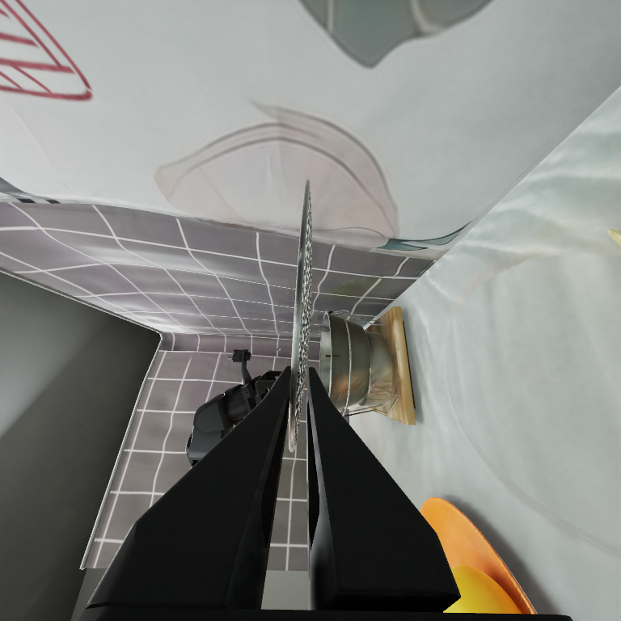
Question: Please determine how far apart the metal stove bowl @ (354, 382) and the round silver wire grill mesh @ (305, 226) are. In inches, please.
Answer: Somewhere around 12.3 in.

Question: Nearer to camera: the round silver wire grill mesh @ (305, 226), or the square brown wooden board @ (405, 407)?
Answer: Pretty sure it's the round silver wire grill mesh.

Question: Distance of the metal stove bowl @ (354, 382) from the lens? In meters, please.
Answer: Depth: 0.350 m.

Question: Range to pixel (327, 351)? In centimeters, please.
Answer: 54.7 cm.

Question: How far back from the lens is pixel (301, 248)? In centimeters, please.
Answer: 9.9 cm, roughly.

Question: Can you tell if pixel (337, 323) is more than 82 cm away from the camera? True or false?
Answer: False

